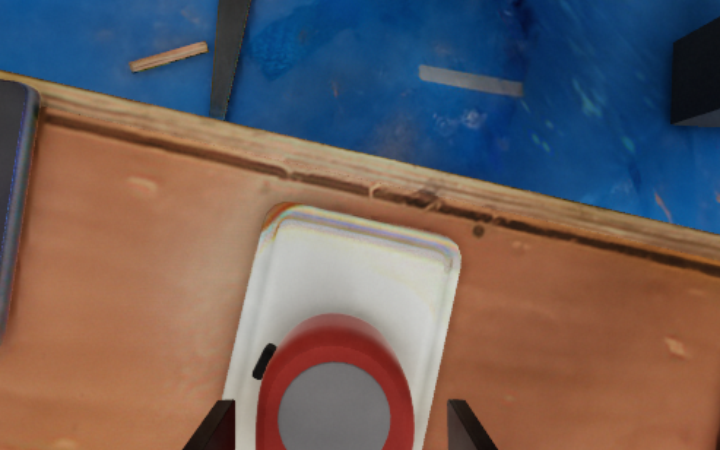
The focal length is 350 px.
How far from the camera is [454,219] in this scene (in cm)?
21.7

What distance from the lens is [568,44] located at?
0.571 meters

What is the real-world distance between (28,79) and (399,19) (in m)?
0.497

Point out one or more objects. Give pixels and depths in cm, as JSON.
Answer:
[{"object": "red tape measure", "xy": [343, 420], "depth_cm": 15.8}, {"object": "small wooden strip", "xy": [175, 53], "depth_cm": 52.9}]

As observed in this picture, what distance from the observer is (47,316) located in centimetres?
20.3

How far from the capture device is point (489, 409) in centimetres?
21.8

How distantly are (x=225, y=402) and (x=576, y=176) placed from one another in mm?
600

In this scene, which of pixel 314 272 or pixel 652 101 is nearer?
pixel 314 272

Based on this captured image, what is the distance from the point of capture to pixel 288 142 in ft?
0.697

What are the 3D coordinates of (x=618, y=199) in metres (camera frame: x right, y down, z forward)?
(0.403, -0.041, 0.574)

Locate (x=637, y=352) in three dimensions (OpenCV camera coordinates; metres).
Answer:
(0.167, 0.077, 0.223)

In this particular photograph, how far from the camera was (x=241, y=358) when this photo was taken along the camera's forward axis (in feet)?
0.670

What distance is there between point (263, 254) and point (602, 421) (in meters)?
0.226

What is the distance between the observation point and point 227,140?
21.0cm

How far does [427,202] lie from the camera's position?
0.709ft

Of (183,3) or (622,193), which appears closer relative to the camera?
(183,3)

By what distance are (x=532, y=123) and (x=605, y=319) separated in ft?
1.394
